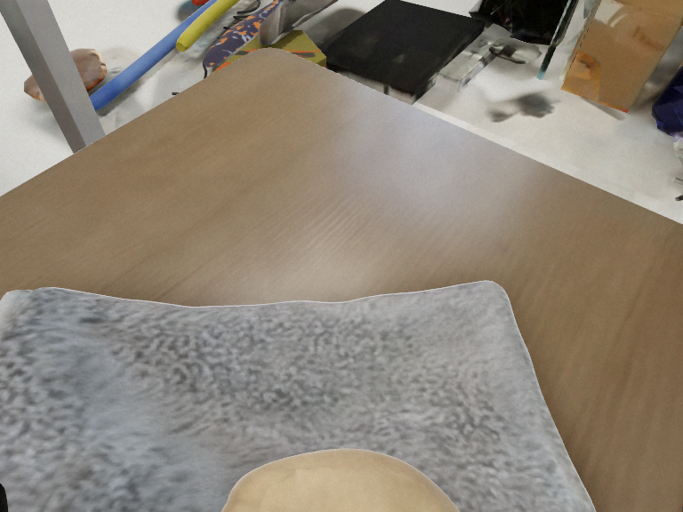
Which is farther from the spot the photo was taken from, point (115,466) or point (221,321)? point (221,321)
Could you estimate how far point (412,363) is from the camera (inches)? 5.9
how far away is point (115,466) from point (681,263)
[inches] 9.2
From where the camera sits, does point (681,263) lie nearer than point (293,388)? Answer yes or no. no
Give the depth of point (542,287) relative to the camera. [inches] 7.6
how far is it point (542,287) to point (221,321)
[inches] 5.2
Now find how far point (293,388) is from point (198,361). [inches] 1.2
